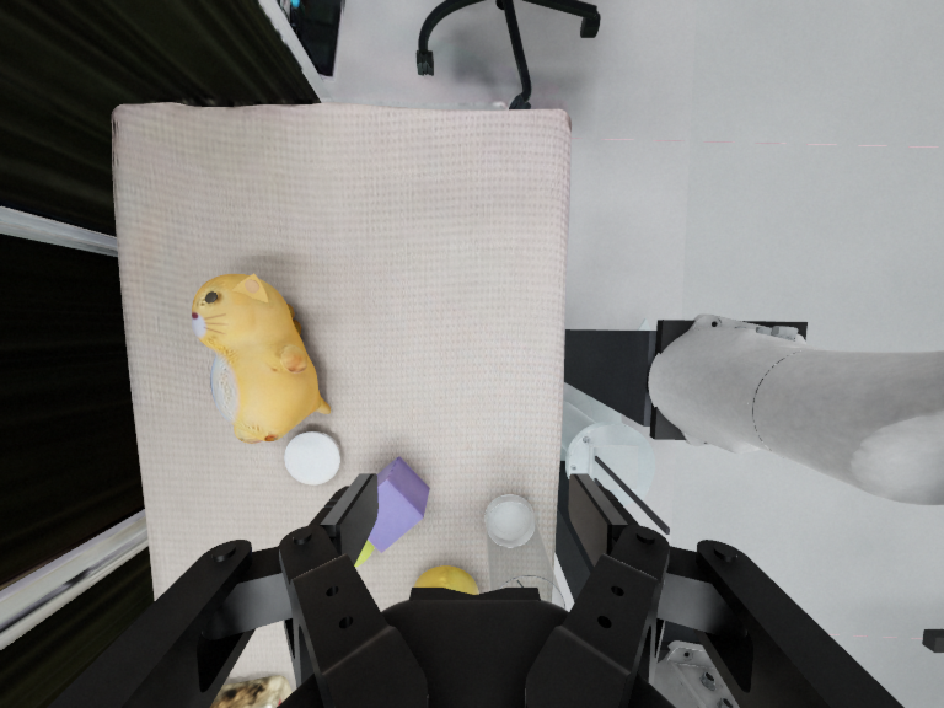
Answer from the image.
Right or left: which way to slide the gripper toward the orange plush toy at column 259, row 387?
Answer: left
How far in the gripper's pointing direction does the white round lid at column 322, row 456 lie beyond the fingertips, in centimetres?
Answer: roughly 27 centimetres
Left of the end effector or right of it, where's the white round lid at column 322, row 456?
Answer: left
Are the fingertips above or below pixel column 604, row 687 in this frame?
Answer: above
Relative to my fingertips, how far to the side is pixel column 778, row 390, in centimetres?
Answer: right by 27 centimetres
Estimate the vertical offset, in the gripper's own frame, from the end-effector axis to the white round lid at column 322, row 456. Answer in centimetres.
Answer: down by 11 centimetres
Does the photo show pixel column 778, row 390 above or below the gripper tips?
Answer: above
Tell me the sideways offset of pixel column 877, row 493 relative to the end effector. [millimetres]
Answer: right by 296 millimetres
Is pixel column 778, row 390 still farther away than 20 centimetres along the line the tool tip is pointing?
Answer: no
